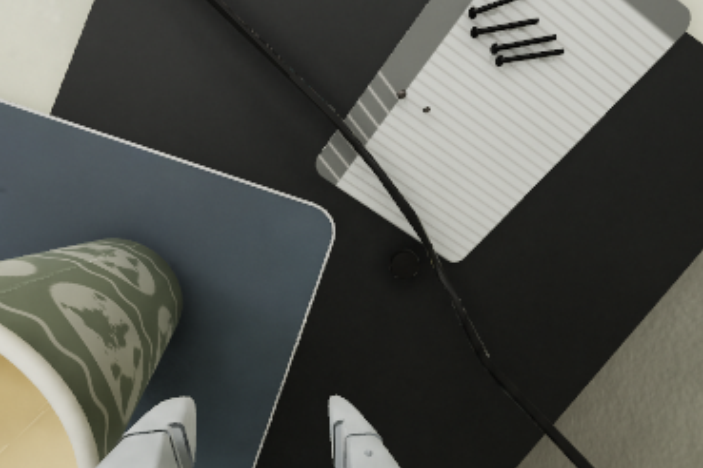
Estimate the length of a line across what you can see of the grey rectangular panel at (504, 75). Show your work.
Actual size ≈ 8.1 cm
Opposite edges: (428, 3), (575, 142)
Size in pixels = √((575 - 428)² + (142 - 3)²) = 202 px
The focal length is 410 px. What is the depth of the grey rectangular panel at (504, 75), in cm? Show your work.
Depth = focal length × actual size / size in pixels = 410 × 8.1 / 202 = 16.4 cm
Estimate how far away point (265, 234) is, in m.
0.177
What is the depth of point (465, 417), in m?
0.201
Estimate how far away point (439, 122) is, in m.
0.165
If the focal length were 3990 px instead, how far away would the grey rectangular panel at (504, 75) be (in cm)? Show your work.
Depth = focal length × actual size / size in pixels = 3990 × 8.1 / 202 = 160.0 cm
